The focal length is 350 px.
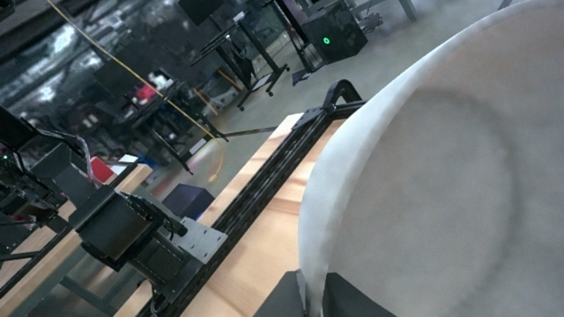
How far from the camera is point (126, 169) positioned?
1.568 metres

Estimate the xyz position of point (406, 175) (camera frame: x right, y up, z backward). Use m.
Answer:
(0.057, -0.008, -0.160)

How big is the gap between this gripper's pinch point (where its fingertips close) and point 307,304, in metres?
0.021

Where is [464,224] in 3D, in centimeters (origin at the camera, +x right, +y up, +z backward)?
(9.2, -3.4, -17.7)

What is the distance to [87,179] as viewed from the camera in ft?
1.730

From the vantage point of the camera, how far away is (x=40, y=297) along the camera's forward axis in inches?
48.83

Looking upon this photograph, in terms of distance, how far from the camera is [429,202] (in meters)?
0.167

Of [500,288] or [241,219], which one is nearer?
[500,288]

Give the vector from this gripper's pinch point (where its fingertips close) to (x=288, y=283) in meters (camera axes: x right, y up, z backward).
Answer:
(-0.006, 0.007, 0.014)

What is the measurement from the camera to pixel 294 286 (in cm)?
8.9

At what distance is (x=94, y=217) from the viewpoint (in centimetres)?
43.3

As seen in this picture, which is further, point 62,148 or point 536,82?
point 62,148

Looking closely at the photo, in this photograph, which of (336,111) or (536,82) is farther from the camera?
(336,111)

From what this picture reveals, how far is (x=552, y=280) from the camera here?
0.170 m

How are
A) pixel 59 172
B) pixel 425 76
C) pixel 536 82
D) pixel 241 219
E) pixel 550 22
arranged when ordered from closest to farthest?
1. pixel 425 76
2. pixel 550 22
3. pixel 536 82
4. pixel 241 219
5. pixel 59 172

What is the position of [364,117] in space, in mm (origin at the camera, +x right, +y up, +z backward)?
(22, 11, -95)

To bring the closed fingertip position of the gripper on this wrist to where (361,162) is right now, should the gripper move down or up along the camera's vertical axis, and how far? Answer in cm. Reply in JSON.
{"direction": "up", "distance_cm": 3.8}

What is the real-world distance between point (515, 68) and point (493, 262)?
0.106 meters

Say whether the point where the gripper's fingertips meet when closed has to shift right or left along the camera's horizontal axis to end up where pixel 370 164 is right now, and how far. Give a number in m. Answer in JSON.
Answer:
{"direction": "right", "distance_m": 0.031}

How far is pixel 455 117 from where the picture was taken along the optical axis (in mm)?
164

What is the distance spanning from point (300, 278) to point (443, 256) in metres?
0.115

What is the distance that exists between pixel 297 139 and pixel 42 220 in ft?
4.017

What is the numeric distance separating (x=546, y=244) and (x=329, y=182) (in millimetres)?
150

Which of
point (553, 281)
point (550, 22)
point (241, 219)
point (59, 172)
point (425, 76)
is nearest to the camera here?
point (425, 76)

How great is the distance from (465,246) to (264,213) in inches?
15.17

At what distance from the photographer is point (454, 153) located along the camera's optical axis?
0.168m

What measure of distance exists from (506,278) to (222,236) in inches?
15.59
